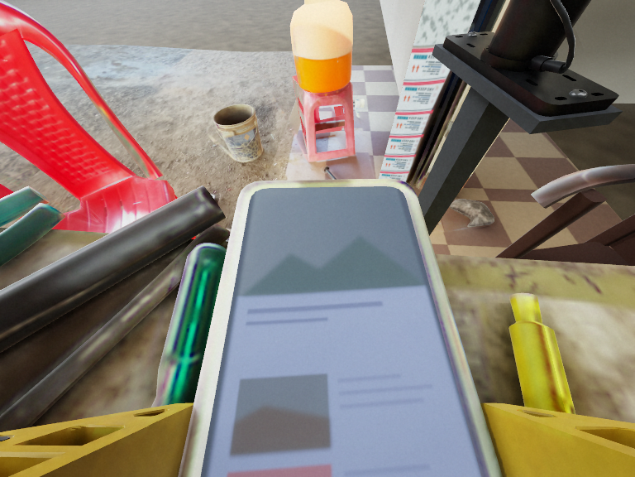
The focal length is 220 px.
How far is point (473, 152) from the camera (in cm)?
32.1
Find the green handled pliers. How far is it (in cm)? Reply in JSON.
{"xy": [18, 202], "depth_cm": 15.1}
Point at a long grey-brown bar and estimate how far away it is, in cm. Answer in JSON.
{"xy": [37, 403], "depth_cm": 9.0}
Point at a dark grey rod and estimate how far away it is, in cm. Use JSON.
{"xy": [105, 254], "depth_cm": 11.0}
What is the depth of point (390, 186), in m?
0.101
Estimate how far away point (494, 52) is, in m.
0.236
